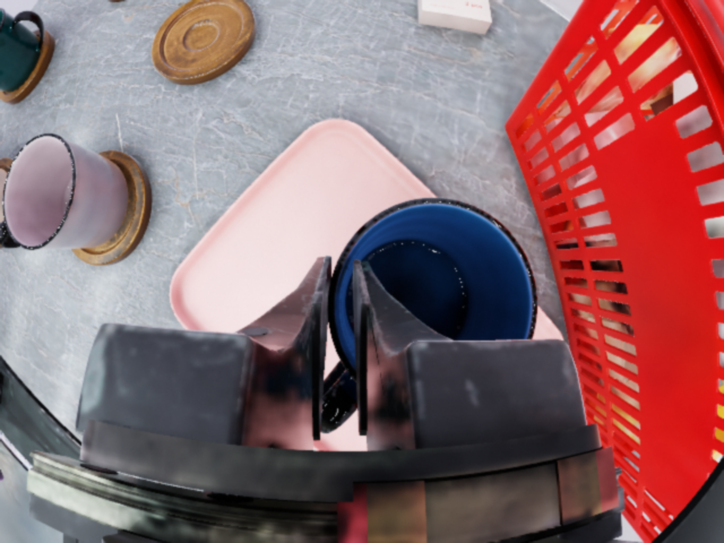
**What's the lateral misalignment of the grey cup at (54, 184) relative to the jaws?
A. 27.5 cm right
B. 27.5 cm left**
B

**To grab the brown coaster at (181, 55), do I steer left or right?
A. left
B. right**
A

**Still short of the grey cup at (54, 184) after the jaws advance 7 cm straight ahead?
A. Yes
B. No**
A

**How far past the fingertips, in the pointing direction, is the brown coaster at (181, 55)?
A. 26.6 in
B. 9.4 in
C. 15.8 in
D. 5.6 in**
B

